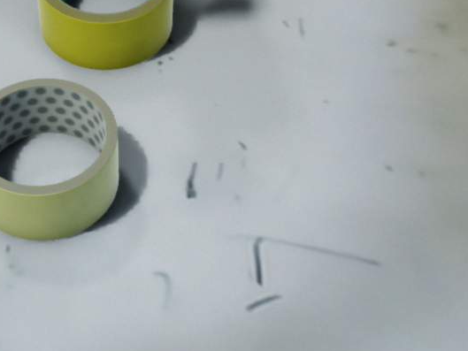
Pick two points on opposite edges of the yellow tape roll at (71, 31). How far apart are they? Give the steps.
True size ≈ 9.2 cm
Edges: (37, 0), (173, 0)
Size in pixels = 173 − 37 = 136 px
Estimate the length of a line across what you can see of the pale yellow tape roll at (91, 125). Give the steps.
True size ≈ 9.8 cm
Edges: (41, 78), (41, 240)
Size in pixels = 240 − 78 = 162 px
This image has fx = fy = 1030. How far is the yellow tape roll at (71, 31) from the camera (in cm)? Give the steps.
Depth = focal length × true size ÷ size in pixels = 1030 × 9.2 ÷ 136 = 69.7 cm
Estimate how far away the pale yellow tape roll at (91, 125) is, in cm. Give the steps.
Depth = focal length × true size ÷ size in pixels = 1030 × 9.8 ÷ 162 = 62.3 cm
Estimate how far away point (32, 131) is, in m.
0.660
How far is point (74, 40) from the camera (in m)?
0.690
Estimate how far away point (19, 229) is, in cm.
60.0
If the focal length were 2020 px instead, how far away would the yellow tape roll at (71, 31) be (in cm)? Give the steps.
Depth = focal length × true size ÷ size in pixels = 2020 × 9.2 ÷ 136 = 136.6 cm
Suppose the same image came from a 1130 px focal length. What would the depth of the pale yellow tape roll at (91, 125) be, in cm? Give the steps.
Depth = focal length × true size ÷ size in pixels = 1130 × 9.8 ÷ 162 = 68.4 cm
